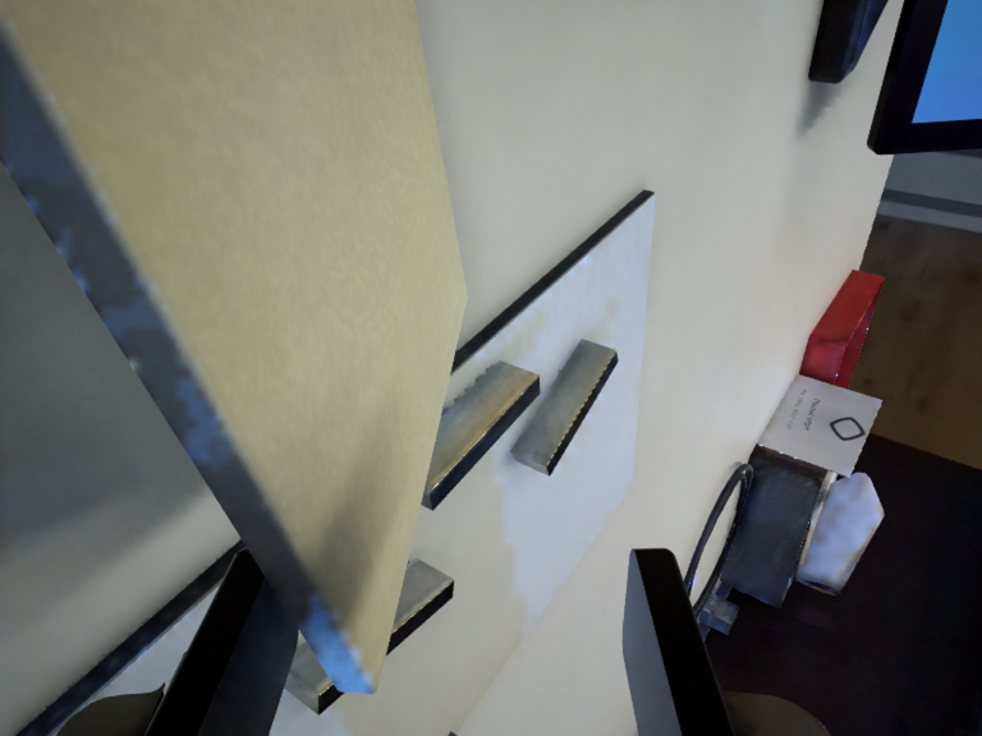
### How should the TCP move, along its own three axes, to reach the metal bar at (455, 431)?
0.005 metres left; 0.027 metres down; 0.097 metres forward

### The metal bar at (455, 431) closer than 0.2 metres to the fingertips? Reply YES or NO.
YES

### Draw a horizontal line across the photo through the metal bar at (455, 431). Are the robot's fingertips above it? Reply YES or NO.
NO

